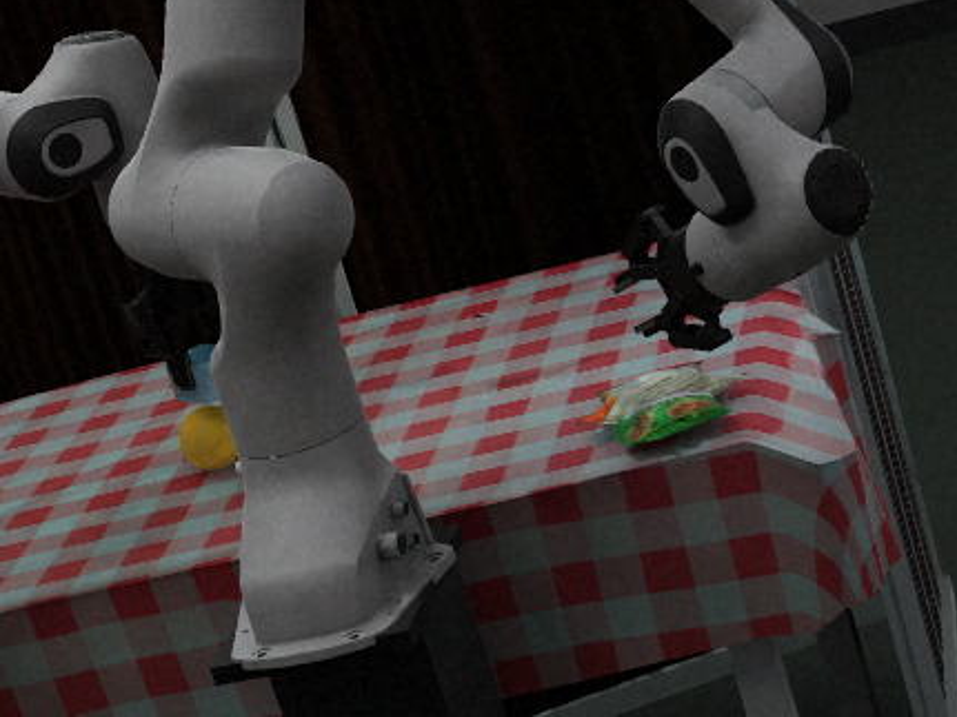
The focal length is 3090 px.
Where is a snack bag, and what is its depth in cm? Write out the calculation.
Pixel: (684, 407)
Edge pixels: (615, 433), (716, 399)
Span in pixels = √((716 - 615)² + (433 - 399)²) = 107 px
True span ≈ 9.5 cm
Depth = focal length · true span / span in pixels = 3090 · 9.5 / 107 = 274.3 cm
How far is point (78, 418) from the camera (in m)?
3.255
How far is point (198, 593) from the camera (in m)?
2.760
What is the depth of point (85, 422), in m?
3.234
